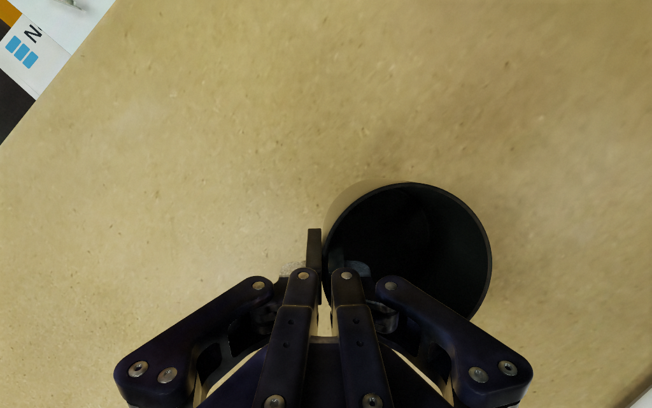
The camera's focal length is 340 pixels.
> Depth reading at the surface at (524, 248)? [centimetres] Answer in JSON.
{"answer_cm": 30.3}
> How far apart are the surface at (69, 238) and the surface at (524, 248) in real space, point to point? [centimetres] Answer in JSON.
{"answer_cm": 40.7}
> How far is the surface at (46, 330) away from the surface at (650, 171)? [centimetres] Answer in JSON.
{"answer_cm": 56.1}
